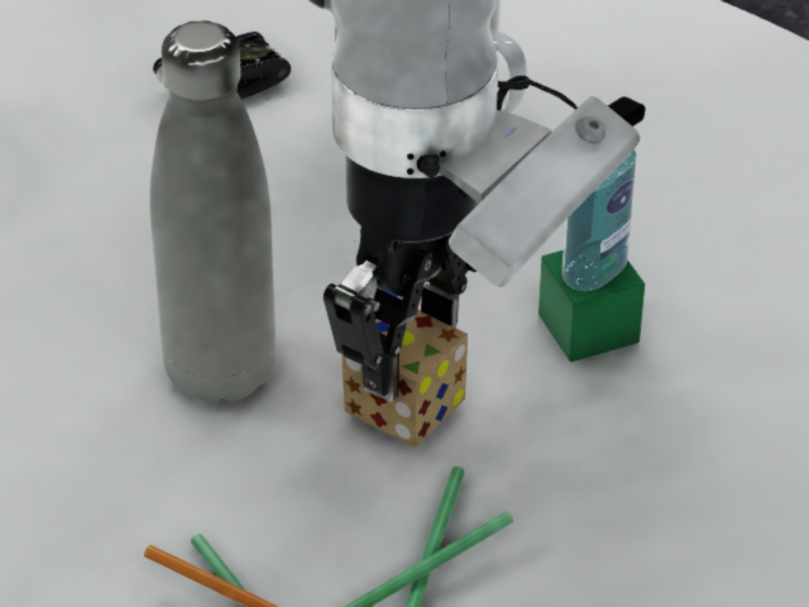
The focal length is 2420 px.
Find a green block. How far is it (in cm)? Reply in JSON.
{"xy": [589, 333], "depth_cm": 149.0}
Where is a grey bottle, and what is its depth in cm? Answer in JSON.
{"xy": [230, 273], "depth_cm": 139.9}
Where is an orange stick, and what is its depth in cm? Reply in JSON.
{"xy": [235, 593], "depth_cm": 132.7}
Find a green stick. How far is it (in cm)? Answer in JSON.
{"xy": [465, 544], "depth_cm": 136.3}
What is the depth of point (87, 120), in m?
1.680
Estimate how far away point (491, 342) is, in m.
1.515
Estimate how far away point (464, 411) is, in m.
1.469
